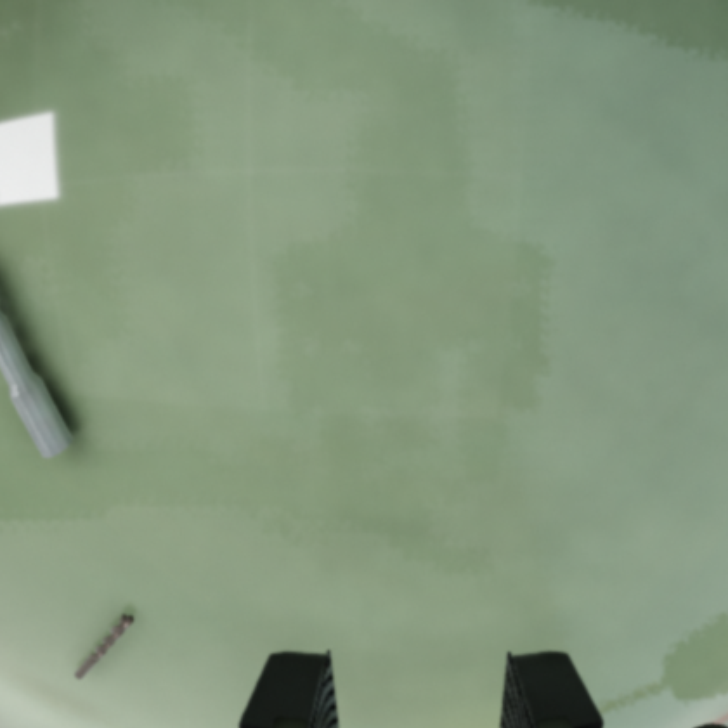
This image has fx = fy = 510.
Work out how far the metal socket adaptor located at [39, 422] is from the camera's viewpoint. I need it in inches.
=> 3.0 in.
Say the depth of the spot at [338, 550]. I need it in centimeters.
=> 9.2 cm.
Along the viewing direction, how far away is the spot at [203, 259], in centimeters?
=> 7.0 cm.
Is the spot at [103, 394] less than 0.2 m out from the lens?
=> Yes.
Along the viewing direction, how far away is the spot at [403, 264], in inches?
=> 2.7 in.
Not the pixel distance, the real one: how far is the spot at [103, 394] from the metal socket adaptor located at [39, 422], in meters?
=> 0.013 m.
